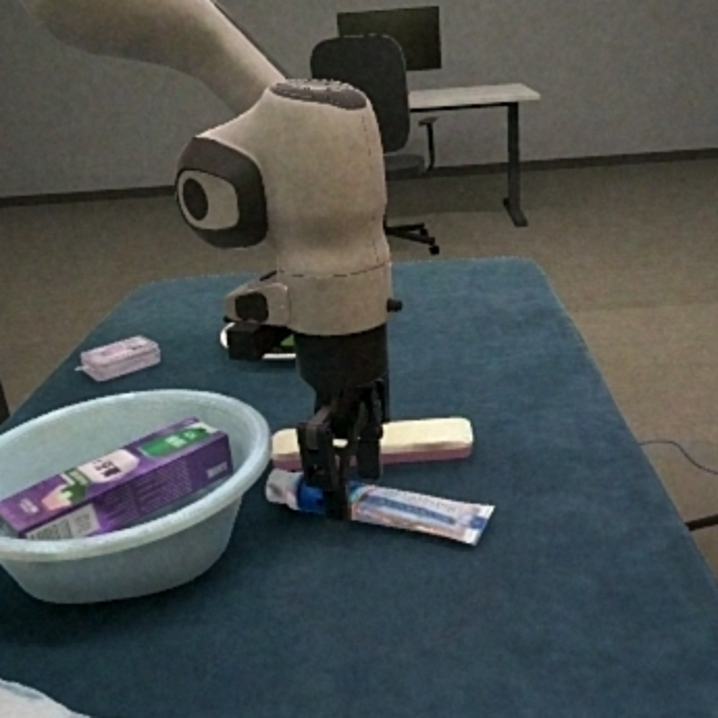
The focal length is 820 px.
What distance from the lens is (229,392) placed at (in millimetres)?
997

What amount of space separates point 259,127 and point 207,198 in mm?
70

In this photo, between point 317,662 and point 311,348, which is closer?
point 317,662

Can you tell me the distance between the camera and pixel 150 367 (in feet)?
3.588

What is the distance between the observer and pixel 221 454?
0.726 metres

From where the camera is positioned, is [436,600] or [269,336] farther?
[269,336]

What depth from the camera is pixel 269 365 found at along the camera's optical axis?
1065 mm

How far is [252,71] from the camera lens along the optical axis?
2.366 ft

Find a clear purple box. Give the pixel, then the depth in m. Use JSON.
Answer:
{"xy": [136, 354], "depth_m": 1.079}

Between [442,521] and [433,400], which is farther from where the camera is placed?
[433,400]

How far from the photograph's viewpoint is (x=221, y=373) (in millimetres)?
1053

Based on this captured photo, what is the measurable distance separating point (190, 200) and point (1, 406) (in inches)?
26.44

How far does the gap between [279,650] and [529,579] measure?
0.636ft

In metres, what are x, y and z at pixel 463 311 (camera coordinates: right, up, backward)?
(0.152, 0.070, -1.191)

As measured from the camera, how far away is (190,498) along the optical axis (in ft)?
2.531

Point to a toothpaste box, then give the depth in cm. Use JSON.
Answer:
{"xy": [204, 448], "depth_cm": 71.3}

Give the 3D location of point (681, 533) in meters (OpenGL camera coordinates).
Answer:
(0.262, -0.142, -0.658)

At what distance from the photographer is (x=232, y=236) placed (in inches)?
24.67

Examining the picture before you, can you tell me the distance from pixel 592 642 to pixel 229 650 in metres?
0.252
